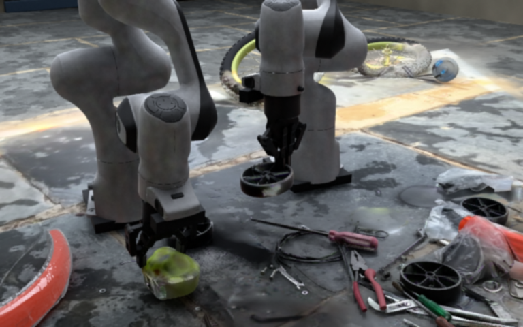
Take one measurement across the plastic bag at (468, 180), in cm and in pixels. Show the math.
Real size ≈ 20.8 cm
Endpoints: (435, 182), (513, 178)
Size in pixels = √((513 - 435)² + (182 - 178)²) = 78 px
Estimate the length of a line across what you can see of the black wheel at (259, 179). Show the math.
Real size ≈ 10.7 cm
Endpoints: (240, 179), (293, 179)
Size in pixels = 293 - 240 = 53 px
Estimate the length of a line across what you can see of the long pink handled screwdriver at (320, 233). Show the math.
Real size ≈ 29.0 cm
Endpoints: (250, 219), (377, 245)
Size in pixels = √((377 - 250)² + (245 - 219)²) = 130 px
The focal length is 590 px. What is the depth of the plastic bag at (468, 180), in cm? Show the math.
Depth = focal length × real size / size in pixels = 590 × 20.8 / 78 = 157.3 cm
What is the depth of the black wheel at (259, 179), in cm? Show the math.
Depth = focal length × real size / size in pixels = 590 × 10.7 / 53 = 119.1 cm
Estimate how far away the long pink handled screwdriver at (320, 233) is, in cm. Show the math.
Depth = focal length × real size / size in pixels = 590 × 29.0 / 130 = 131.6 cm
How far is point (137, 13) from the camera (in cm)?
99.7
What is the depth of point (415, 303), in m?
1.05
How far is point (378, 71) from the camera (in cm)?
273.1
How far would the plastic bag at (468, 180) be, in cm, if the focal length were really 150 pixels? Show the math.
Depth = focal length × real size / size in pixels = 150 × 20.8 / 78 = 40.0 cm
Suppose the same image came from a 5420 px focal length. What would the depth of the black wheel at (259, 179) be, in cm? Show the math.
Depth = focal length × real size / size in pixels = 5420 × 10.7 / 53 = 1094.2 cm
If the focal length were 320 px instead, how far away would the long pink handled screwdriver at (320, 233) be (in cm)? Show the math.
Depth = focal length × real size / size in pixels = 320 × 29.0 / 130 = 71.4 cm
